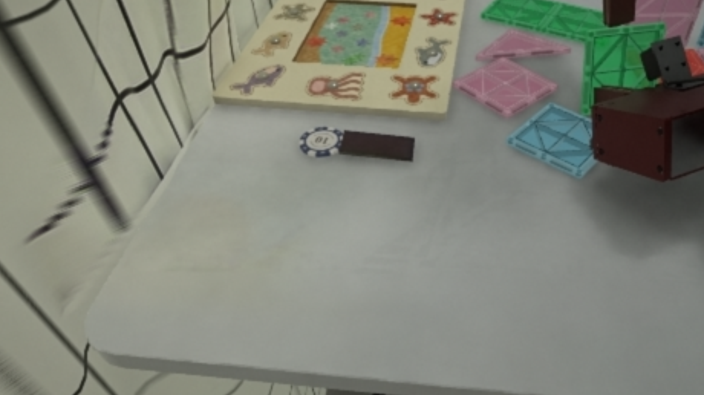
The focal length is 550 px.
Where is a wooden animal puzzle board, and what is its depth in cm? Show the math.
Pixel: (351, 32)
Edges: (252, 36), (457, 50)
Apparent size = sqrt((457 - 252)**2 + (50 - 36)**2) = 205 px
Actual size ~ 22.5 cm
Distance = focal length * actual size / apparent size = 550 * 22.5 / 205 = 60.4 cm
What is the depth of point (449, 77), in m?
0.542
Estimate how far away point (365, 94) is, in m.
0.521
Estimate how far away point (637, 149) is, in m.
0.374
